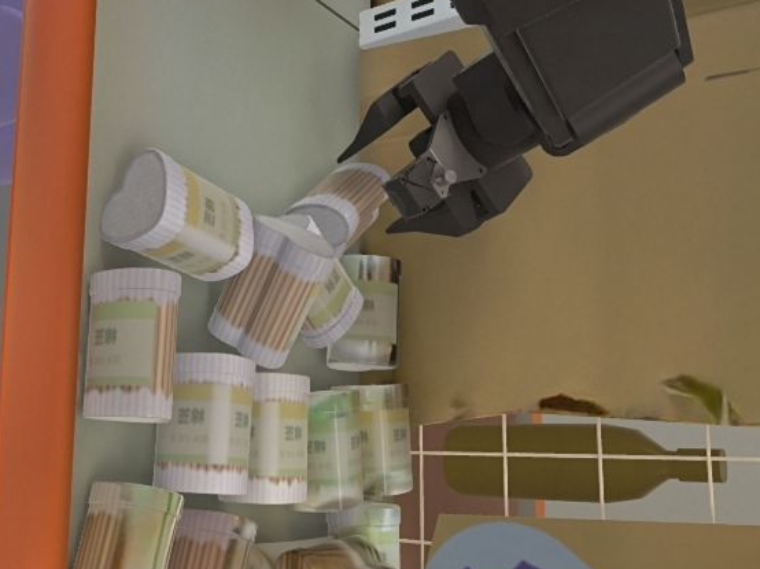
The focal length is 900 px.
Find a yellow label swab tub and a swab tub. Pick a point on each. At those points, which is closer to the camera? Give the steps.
Yellow label swab tub: pixel (210, 232), depth ≈ 48.7 cm
Swab tub: pixel (366, 180), depth ≈ 63.0 cm
Depths: 48.7 < 63.0
Answer: yellow label swab tub
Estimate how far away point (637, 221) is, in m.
0.587
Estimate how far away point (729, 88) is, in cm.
56.9
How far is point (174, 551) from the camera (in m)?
0.489
